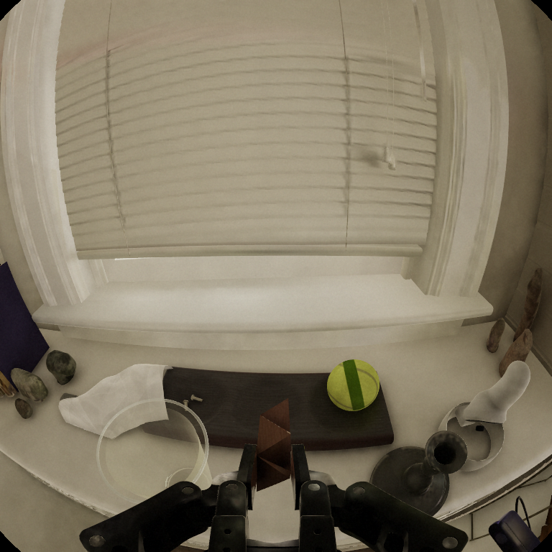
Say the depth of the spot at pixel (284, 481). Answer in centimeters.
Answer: 21.2
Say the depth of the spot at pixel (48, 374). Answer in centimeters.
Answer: 31.7
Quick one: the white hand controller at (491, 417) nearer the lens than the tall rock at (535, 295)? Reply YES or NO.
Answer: YES
